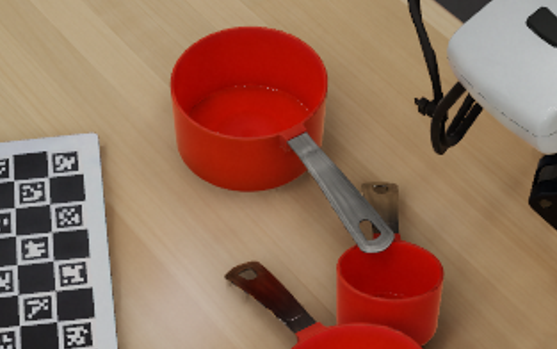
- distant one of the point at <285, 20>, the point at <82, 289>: The point at <285, 20>
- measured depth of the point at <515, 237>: 76.1 centimeters
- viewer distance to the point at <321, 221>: 76.6 centimeters
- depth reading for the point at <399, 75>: 84.0 centimeters
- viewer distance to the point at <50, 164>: 78.1 centimeters
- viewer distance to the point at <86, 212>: 75.9 centimeters
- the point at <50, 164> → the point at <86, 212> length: 4.2 centimeters
